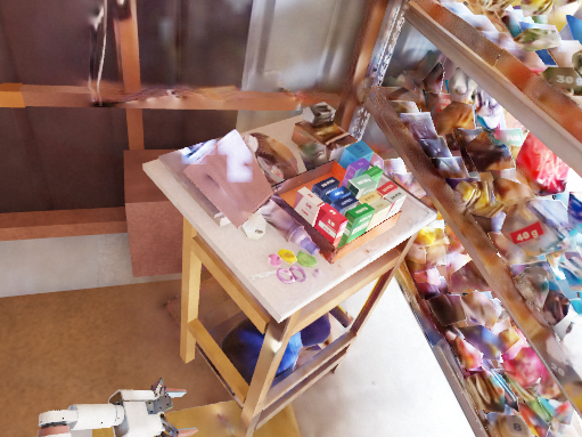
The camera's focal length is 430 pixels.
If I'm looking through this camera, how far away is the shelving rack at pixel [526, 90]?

37.0 inches

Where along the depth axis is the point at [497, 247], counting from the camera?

41.1 inches

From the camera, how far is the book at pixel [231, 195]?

33.0 inches

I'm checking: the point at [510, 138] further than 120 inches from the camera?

No

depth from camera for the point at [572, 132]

33.2 inches

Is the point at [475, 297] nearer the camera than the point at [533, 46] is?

No

